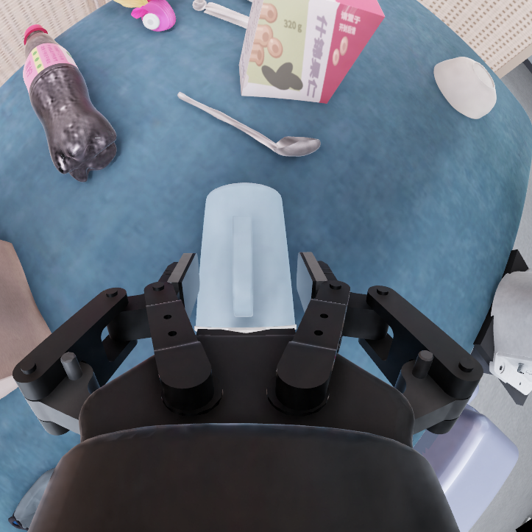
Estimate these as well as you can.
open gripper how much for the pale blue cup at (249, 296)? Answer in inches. 2.6 in.
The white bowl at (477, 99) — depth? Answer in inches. 12.9 in.
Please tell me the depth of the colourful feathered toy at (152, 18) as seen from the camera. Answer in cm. 27.9 cm.
